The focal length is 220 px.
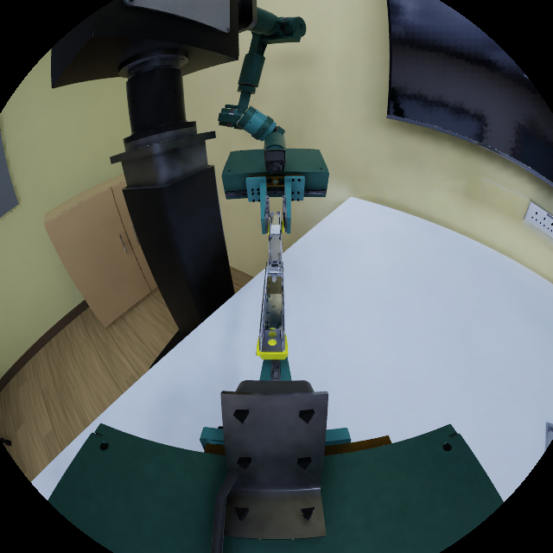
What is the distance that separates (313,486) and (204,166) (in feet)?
1.422

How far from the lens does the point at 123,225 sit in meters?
1.101

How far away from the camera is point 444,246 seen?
575 millimetres

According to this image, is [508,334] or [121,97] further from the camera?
[121,97]

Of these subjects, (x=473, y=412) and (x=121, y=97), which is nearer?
(x=473, y=412)

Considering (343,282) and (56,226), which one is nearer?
(343,282)

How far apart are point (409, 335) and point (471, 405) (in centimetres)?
17.9

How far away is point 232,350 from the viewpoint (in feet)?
1.098

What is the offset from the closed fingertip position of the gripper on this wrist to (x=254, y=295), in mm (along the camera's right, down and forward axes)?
(-43, -23, 283)

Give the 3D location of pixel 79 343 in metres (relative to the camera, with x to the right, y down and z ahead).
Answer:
(-1.423, 0.483, 1.091)

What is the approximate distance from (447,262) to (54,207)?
2096 millimetres

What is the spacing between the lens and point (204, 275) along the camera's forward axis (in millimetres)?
432

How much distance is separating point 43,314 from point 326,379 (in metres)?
1.989

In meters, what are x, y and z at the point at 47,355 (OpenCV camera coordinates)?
(-1.746, 0.604, 0.955)

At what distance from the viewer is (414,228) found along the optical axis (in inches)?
26.08

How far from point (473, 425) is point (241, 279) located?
1544 mm

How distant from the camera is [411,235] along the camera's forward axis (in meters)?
0.622

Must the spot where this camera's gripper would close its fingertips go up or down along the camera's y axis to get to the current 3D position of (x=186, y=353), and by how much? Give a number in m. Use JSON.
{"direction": "down", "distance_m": 0.067}

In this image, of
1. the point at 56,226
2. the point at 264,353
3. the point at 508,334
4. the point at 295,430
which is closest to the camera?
the point at 295,430

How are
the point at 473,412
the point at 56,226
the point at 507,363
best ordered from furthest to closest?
the point at 56,226 > the point at 507,363 > the point at 473,412

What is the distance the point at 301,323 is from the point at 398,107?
65.2cm

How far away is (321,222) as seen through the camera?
674mm

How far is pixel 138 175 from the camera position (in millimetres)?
292

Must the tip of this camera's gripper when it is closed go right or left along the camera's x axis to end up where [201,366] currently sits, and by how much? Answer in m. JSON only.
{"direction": "left", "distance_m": 0.115}

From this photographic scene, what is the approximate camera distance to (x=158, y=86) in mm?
212

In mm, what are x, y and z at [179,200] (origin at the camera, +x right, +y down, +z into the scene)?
(-155, -120, 315)

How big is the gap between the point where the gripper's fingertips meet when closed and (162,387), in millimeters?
242
